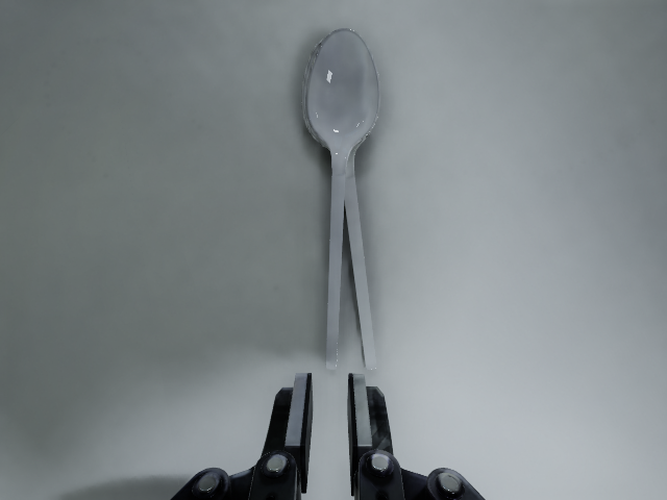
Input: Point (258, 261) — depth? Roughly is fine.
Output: 19 cm
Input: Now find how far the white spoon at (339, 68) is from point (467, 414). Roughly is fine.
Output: 18 cm
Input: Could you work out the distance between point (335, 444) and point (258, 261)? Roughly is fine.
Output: 10 cm
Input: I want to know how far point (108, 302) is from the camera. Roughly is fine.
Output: 18 cm
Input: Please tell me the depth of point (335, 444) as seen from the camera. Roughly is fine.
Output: 18 cm
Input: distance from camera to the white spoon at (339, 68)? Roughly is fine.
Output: 18 cm
